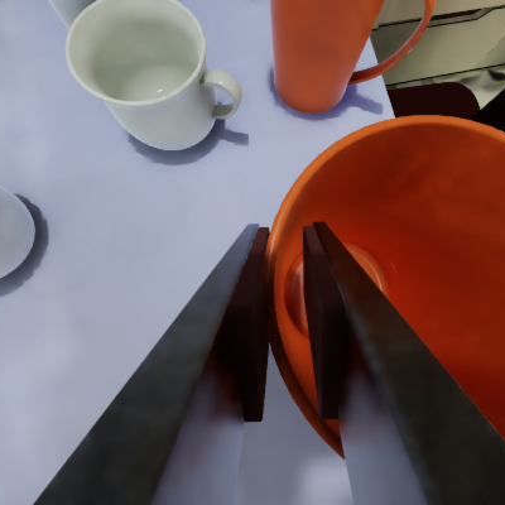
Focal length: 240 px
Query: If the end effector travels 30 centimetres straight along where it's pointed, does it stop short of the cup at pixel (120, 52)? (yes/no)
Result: No.
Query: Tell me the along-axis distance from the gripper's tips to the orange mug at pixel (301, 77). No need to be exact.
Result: Roughly 16 centimetres.
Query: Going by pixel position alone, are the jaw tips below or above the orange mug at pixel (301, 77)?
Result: Below.
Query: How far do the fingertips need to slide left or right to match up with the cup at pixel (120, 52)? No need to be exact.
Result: Left: 12 centimetres.
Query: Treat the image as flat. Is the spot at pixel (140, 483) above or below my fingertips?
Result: Below.
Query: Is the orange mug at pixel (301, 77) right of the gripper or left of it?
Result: Right.
